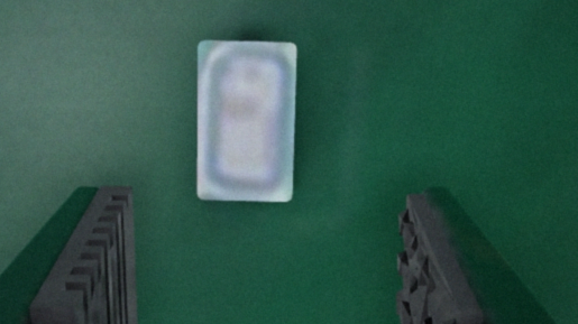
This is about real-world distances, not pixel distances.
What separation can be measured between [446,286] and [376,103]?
0.058 metres

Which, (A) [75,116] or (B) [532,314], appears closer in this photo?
(B) [532,314]

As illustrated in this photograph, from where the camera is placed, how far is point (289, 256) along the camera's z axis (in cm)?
15.8

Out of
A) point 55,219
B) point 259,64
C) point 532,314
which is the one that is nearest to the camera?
point 532,314

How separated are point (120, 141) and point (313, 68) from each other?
3.2 centimetres

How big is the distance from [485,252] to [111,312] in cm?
4.1

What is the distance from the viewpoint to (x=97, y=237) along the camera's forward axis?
0.107 metres

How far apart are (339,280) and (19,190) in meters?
0.052

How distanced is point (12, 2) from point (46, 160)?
0.024 metres

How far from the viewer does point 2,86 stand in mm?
151

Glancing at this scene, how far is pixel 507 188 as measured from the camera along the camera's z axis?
6.14 inches

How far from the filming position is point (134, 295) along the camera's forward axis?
127mm

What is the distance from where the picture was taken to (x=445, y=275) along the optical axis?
0.099 metres

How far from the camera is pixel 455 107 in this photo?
15.2cm

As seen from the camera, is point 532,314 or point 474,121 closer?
point 532,314

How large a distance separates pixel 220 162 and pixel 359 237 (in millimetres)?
25

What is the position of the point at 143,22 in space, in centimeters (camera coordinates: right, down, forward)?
(-2.2, -2.1, 14.8)

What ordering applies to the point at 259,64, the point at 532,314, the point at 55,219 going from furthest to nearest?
the point at 259,64
the point at 55,219
the point at 532,314

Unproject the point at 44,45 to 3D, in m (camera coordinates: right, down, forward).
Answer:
(-0.037, -0.017, 0.149)

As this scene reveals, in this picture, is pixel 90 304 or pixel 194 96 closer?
pixel 90 304

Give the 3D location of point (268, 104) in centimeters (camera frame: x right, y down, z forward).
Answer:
(-0.3, -0.9, 15.0)

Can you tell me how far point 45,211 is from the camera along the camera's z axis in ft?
0.511

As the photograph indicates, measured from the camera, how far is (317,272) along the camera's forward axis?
0.522 feet
